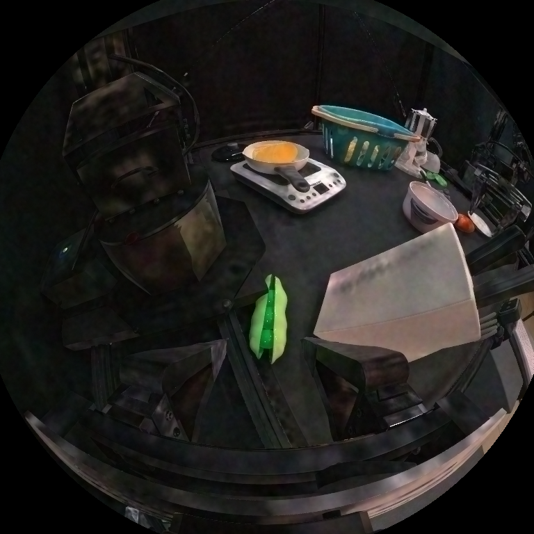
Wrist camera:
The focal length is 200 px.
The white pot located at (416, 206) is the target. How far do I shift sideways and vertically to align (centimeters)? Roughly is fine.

right by 26 and up by 13

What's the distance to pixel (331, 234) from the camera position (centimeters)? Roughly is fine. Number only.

27

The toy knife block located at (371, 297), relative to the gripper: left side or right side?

right

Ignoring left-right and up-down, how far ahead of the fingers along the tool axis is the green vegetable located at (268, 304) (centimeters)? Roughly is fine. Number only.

6

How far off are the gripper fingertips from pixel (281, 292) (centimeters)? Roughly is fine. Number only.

7

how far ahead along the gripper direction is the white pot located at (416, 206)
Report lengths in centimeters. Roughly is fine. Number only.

15

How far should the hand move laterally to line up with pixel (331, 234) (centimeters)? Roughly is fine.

right by 10

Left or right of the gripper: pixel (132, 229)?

left

